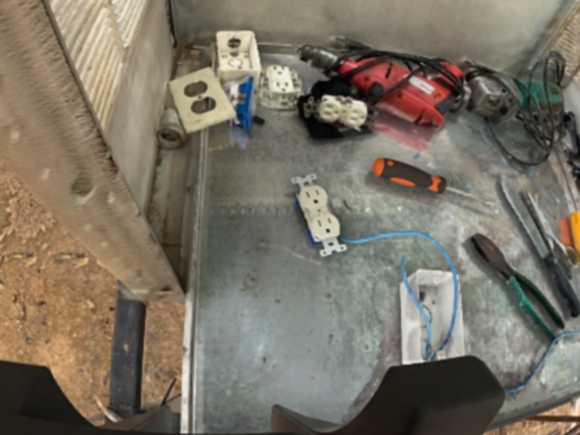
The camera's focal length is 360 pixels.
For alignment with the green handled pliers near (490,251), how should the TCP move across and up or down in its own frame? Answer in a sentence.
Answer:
The gripper should go 363 millimetres to the right and 46 millimetres down.
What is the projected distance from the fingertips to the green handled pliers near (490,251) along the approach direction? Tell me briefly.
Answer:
Looks like 248 millimetres.
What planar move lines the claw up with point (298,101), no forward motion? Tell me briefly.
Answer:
Jog 111 millimetres to the right and 120 millimetres up.
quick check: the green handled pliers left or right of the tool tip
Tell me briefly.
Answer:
The answer is right.
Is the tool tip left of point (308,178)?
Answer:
Yes.
